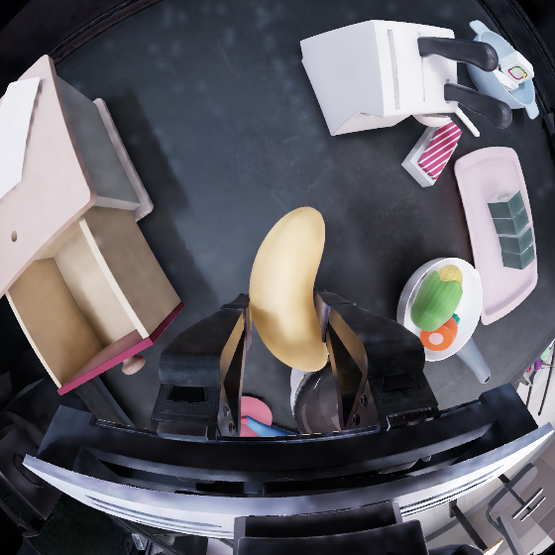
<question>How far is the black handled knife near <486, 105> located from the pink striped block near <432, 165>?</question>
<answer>Straight line: 122 millimetres.</answer>
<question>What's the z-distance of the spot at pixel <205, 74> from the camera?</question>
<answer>Approximately 213 millimetres.</answer>
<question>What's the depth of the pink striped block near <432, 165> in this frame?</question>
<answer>The pink striped block near <432, 165> sits about 220 millimetres away.</answer>
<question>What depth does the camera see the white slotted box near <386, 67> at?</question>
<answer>The white slotted box near <386, 67> sits about 118 millimetres away.</answer>
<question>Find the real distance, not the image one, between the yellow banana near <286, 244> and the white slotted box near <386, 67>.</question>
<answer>I'd say 125 millimetres.</answer>
